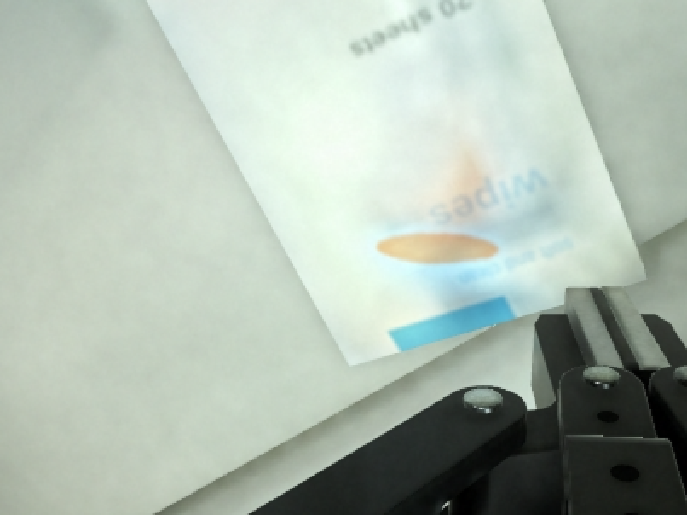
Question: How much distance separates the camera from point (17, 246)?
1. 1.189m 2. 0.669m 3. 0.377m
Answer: 3. 0.377m

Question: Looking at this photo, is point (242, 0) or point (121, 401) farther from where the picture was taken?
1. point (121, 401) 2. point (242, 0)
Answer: 1. point (121, 401)

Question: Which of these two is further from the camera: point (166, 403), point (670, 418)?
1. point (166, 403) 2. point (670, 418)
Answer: 1. point (166, 403)

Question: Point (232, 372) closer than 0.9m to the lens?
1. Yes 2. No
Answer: 1. Yes

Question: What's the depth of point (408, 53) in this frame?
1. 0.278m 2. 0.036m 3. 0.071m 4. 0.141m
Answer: 1. 0.278m

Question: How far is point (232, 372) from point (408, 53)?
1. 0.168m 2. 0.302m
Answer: 1. 0.168m

